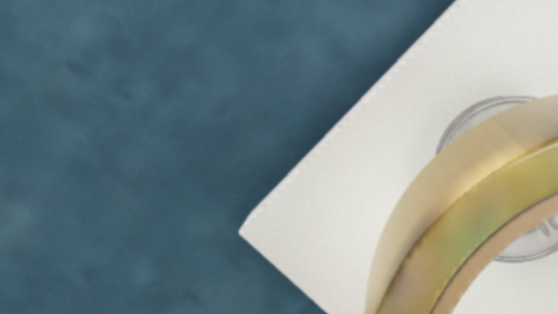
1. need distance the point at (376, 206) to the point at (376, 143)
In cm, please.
Around 2.1 cm.
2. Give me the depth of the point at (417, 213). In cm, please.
The point at (417, 213) sits about 15.1 cm away.
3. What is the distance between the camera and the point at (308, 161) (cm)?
The point at (308, 161) sits about 27.8 cm away.
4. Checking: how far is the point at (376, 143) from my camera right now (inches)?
Looks like 10.8 in.
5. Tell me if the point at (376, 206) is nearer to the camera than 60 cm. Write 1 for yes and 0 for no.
1
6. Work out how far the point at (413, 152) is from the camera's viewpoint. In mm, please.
About 274 mm from the camera.
